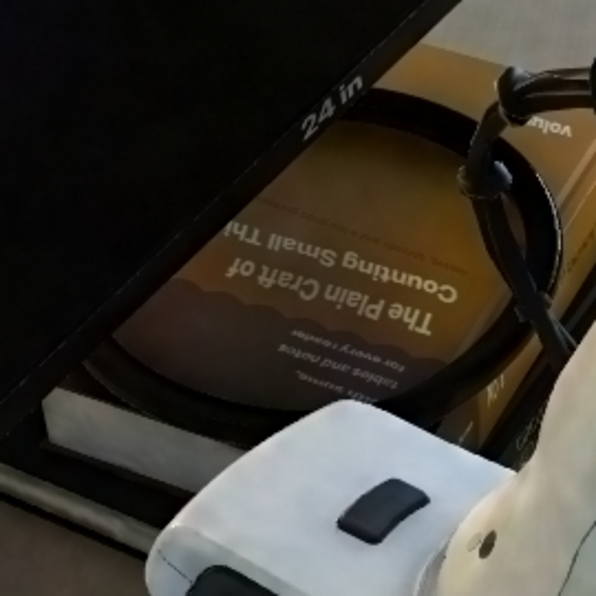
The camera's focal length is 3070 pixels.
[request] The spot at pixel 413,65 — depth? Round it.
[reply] 52 inches
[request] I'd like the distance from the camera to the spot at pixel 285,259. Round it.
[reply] 49 inches
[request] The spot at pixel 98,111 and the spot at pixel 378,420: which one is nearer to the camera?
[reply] the spot at pixel 378,420
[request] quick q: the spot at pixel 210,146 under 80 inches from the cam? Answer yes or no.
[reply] yes
